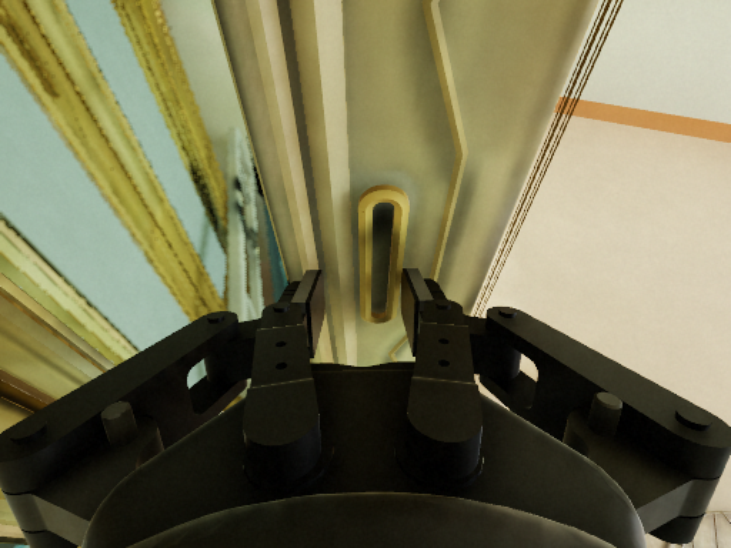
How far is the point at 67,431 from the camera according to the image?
0.065m

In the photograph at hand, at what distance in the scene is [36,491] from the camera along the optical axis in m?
0.062

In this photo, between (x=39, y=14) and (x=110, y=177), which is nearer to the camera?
(x=39, y=14)

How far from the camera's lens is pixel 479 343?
10.7 centimetres

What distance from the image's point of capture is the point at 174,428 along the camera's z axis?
0.289 feet

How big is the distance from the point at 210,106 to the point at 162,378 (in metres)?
0.068

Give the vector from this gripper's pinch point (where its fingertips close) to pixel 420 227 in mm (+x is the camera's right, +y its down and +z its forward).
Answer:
(23, -27, -12)

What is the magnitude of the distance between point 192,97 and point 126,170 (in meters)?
0.037

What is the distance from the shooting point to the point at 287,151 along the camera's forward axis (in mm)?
112

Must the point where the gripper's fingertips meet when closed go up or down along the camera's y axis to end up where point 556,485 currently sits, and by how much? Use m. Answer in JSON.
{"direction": "down", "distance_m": 0.023}

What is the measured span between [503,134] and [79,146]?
0.126 m

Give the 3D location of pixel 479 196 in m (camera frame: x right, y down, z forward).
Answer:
(0.041, -0.028, 0.129)

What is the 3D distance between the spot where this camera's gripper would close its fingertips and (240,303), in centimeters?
5.5

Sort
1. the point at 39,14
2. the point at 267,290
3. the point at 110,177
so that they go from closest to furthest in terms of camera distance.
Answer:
the point at 39,14 → the point at 110,177 → the point at 267,290

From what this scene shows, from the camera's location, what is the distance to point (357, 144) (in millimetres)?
113

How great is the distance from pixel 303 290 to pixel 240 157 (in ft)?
0.165

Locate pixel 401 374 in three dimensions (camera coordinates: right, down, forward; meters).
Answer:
(0.008, 0.023, 0.082)

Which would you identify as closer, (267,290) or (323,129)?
(323,129)

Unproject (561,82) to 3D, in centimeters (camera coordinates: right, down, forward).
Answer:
(5.5, -5.4, 10.0)

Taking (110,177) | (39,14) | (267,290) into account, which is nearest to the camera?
(39,14)

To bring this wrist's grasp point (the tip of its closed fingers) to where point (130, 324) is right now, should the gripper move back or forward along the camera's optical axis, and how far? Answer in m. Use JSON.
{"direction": "forward", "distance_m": 0.029}

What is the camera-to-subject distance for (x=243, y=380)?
0.112 m

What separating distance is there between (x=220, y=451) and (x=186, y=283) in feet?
0.345

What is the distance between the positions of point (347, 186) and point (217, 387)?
0.077 m

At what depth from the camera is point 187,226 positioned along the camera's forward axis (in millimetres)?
124

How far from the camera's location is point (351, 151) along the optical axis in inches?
4.52

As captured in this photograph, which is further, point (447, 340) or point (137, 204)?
point (137, 204)
